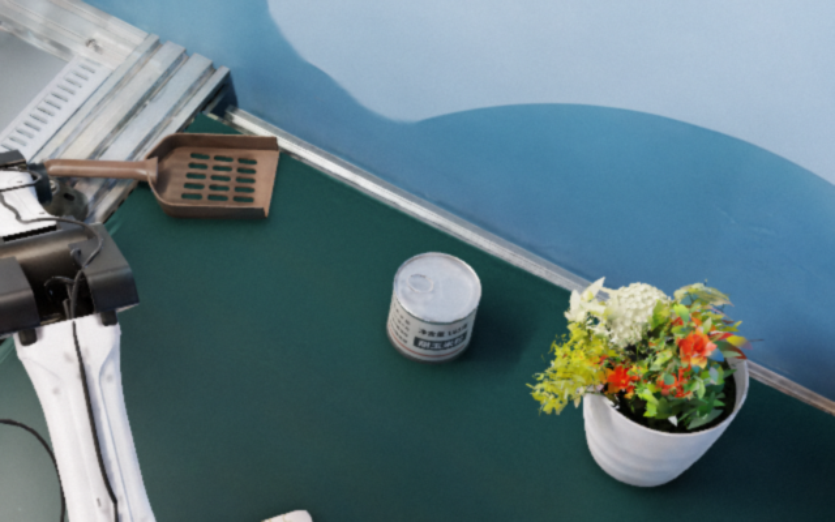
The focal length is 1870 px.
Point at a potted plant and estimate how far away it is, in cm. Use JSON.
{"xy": [689, 364], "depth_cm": 143.9}
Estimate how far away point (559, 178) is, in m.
1.670
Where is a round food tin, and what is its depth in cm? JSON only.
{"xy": [442, 299], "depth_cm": 157.3}
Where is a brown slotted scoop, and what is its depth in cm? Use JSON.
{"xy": [176, 146], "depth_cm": 171.4}
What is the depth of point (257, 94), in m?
1.798
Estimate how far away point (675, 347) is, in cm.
140.1
